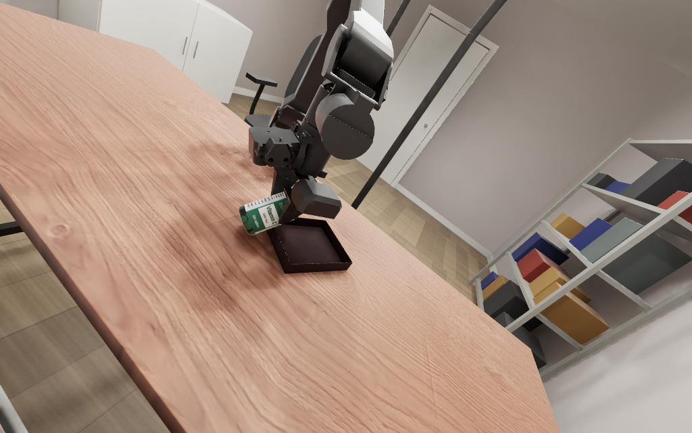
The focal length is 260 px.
Depth difference? the black box at (299,241) vs. the pill bottle at (274,204). In cm, please.
=> 7.3 centimetres
How far away does point (660,421) sit from the point where this was shot? In cm, please.
=> 107.5 centimetres
Tell me the distance between the black box at (299,241) and the pill bottle at (274,204). In cm, please.
=> 10.1 centimetres
So how far is point (150,321) from point (660,421)? In cm, please.
=> 184.6 centimetres
Let me know the depth of point (280,313). In cm, please.
=> 34.0 centimetres
quick q: point (372,124) under 68 centimetres from the cam?
=> Yes
